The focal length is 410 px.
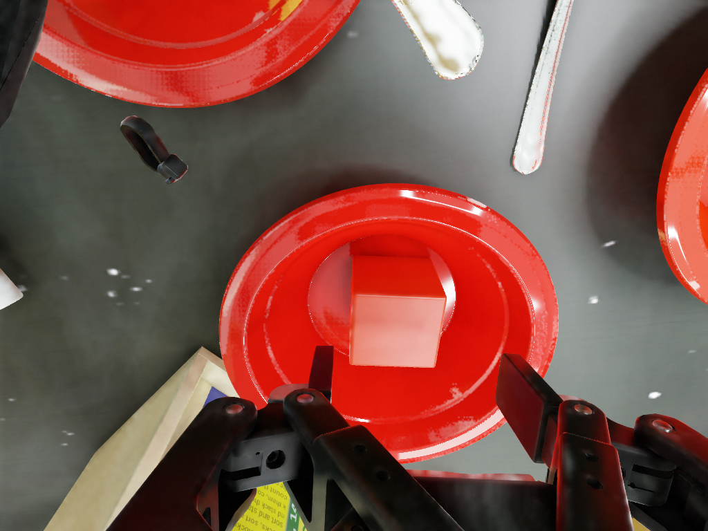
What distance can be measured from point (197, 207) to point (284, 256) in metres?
0.076

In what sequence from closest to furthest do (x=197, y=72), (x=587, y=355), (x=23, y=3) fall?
(x=23, y=3) → (x=197, y=72) → (x=587, y=355)

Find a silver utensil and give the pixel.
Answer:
[540, 103]

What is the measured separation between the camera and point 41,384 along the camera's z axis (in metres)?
0.289

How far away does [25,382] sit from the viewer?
288 mm

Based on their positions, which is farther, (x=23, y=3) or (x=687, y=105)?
(x=687, y=105)

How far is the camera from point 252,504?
0.239 metres

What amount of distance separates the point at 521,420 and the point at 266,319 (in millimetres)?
136

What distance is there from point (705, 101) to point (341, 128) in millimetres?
153

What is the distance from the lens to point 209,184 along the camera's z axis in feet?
0.743

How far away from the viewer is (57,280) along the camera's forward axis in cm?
25.2

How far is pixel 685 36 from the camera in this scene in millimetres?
196

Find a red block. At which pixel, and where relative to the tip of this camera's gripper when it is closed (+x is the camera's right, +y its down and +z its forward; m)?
[388, 296], offset (-0.007, -0.025, 0.035)

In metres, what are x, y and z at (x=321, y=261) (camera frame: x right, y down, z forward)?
(-0.019, -0.003, 0.244)

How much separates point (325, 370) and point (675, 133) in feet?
0.562

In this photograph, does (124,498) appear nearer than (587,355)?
Yes

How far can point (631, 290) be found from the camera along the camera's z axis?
0.259m

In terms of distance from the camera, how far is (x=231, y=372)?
0.725ft

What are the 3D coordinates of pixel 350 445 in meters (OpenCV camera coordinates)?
(-0.001, 0.039, 0.090)
